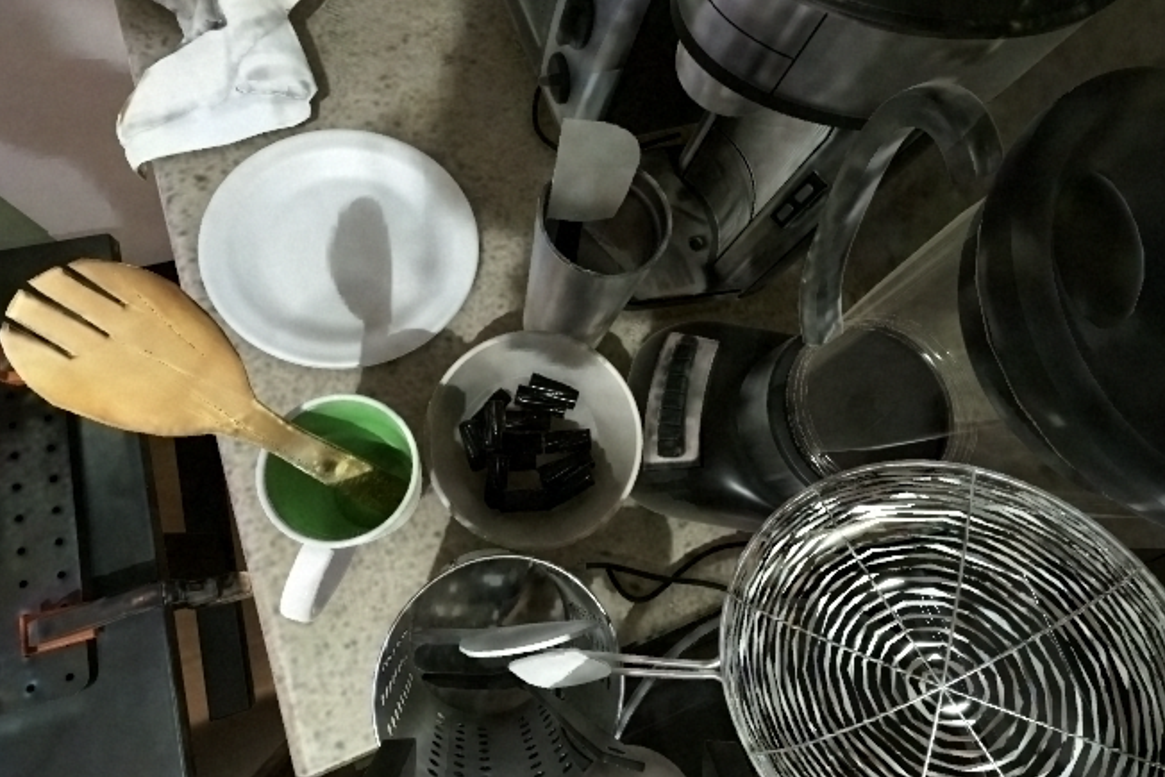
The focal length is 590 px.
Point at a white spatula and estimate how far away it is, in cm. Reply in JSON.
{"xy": [608, 161], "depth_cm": 32.3}
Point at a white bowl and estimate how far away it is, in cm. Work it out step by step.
Location: (597, 386)
Opposite edges: (423, 440), (643, 440)
Span in the image = 643 - 423 = 220 px
Real span ~ 15.5 cm
Distance = focal length * real span / span in the image = 590 * 15.5 / 220 = 41.6 cm
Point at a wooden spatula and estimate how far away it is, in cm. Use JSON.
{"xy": [184, 358], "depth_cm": 25.4}
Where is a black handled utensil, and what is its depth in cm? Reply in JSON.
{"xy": [579, 729], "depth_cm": 24.6}
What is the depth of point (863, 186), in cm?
29.0
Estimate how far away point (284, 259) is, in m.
0.50
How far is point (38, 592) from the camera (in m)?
0.45
